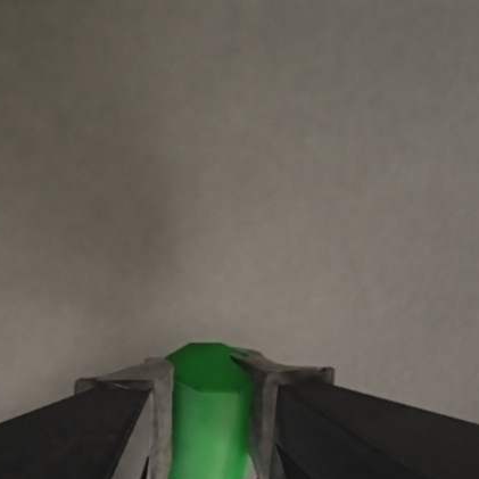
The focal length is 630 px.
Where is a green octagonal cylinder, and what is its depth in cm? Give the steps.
Location: (196, 432)
Endpoints: (171, 444), (247, 443)
Apparent size = sqrt((247 - 171)^2 + (444 - 443)^2) = 76 px
Actual size: about 1.3 cm
Depth = focal length * actual size / apparent size = 630 * 1.3 / 76 = 10.8 cm
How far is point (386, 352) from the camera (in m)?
0.16
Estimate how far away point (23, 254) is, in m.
0.12
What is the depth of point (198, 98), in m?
0.12
